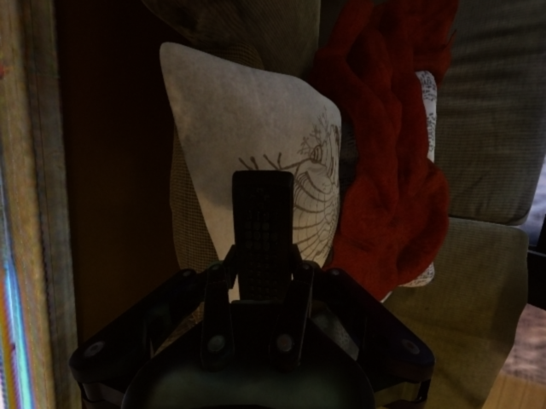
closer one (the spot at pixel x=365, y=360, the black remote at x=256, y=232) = the spot at pixel x=365, y=360
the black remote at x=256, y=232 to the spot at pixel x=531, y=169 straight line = 31 in
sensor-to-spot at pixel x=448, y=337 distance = 20 in
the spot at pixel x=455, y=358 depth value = 20 in
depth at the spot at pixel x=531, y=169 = 17 in
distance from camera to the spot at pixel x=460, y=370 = 20 in
